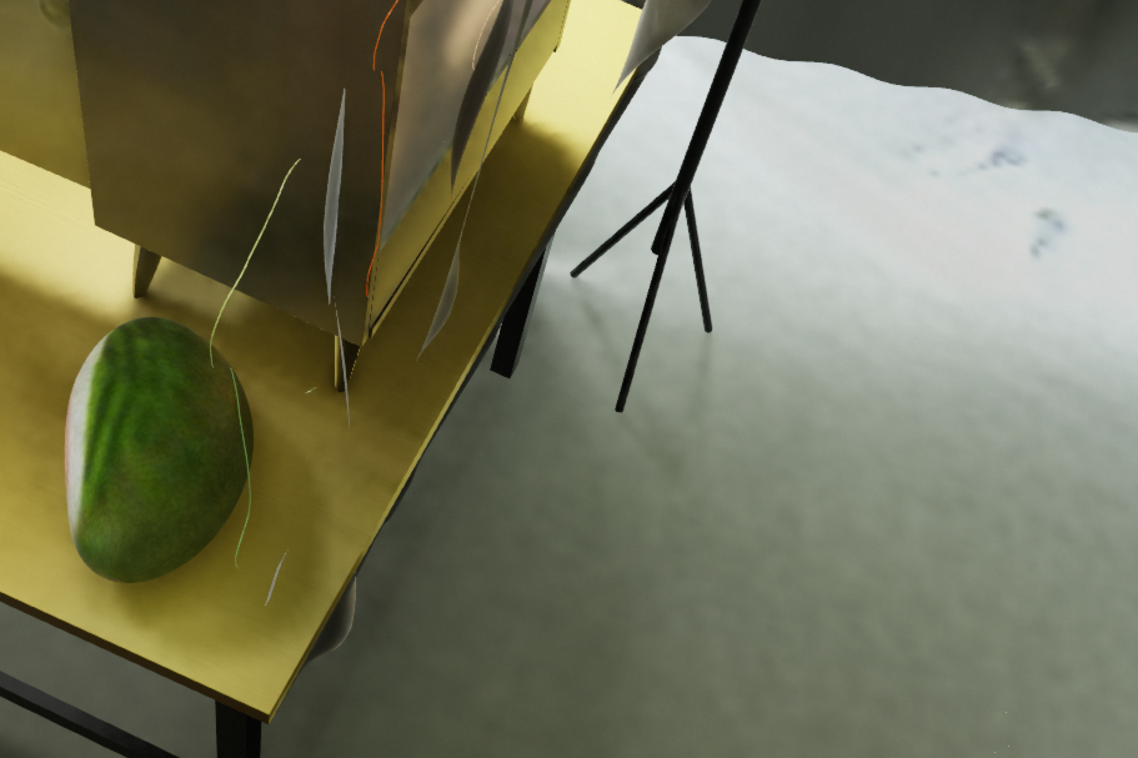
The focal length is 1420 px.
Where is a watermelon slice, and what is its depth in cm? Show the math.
Location: (139, 451)
Edges: (64, 450), (253, 450)
Apparent span = 253 - 64 = 189 px
True span ~ 18.6 cm
Distance = focal length * true span / apparent span = 1420 * 18.6 / 189 = 139.7 cm
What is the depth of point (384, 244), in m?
1.390
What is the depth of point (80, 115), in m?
1.420
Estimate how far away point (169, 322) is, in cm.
148.2
